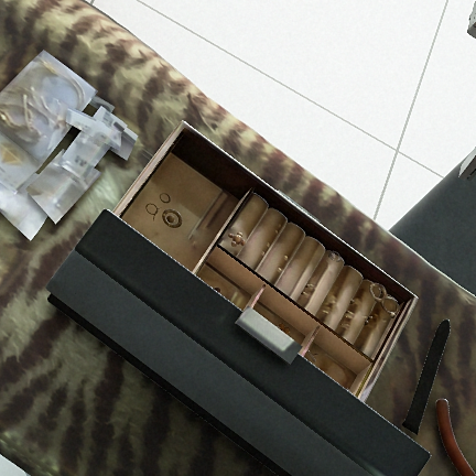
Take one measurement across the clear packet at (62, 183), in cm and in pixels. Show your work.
True size ≈ 3.1 cm
Edge pixels: (45, 167), (78, 198)
Size in pixels = √((78 − 45)² + (198 − 167)²) = 45 px
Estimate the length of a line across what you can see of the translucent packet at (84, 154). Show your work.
True size ≈ 2.2 cm
Edge pixels: (70, 144), (96, 164)
Size in pixels = √((96 − 70)² + (164 − 144)²) = 33 px
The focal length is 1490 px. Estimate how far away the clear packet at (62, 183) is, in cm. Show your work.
Distance = focal length × true size / size in pixels = 1490 × 3.1 / 45 = 102.6 cm
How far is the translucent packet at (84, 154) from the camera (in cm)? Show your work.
Distance = focal length × true size / size in pixels = 1490 × 2.2 / 33 = 99.3 cm
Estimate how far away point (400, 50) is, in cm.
246.1
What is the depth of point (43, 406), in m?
0.916
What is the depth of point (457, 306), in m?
1.079
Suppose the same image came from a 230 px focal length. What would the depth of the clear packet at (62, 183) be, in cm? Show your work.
Distance = focal length × true size / size in pixels = 230 × 3.1 / 45 = 15.8 cm
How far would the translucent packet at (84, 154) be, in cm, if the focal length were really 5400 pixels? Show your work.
Distance = focal length × true size / size in pixels = 5400 × 2.2 / 33 = 360.0 cm
